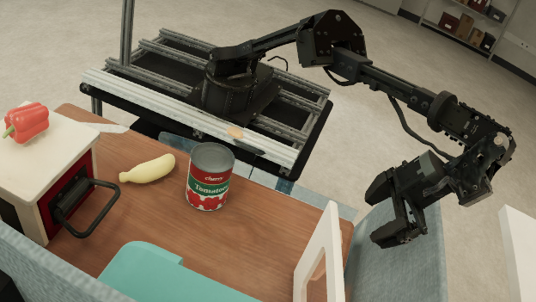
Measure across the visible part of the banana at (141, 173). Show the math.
Physical size ≈ 9.2 cm
Opposite edges: (120, 182), (175, 161)
Apparent size = sqrt((175 - 120)^2 + (182 - 161)^2) = 59 px
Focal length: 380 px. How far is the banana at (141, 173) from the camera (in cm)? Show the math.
Distance = focal length * physical size / apparent size = 380 * 9.2 / 59 = 59.3 cm
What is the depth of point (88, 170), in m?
0.495
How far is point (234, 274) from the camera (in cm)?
49.8
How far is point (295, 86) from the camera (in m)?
0.967
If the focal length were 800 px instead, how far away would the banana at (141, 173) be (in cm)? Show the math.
Distance = focal length * physical size / apparent size = 800 * 9.2 / 59 = 124.7 cm
